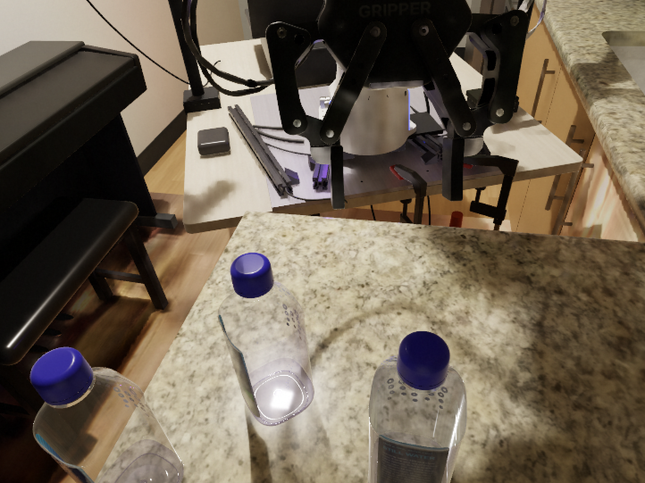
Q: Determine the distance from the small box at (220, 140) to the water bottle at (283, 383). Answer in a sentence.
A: The distance from the small box at (220, 140) to the water bottle at (283, 383) is 0.635 m.
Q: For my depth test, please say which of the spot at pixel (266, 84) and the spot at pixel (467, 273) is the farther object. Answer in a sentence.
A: As for the spot at pixel (266, 84) and the spot at pixel (467, 273), the farther away is the spot at pixel (467, 273).
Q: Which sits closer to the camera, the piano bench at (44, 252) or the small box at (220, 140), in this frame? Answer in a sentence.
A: In the comparison between the piano bench at (44, 252) and the small box at (220, 140), the closer to the camera is the small box.
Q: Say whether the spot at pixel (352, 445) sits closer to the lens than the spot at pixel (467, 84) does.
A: yes
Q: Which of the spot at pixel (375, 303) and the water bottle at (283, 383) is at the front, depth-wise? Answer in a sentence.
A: The spot at pixel (375, 303) and the water bottle at (283, 383) differ in depth, and the closer of them is the water bottle at (283, 383).
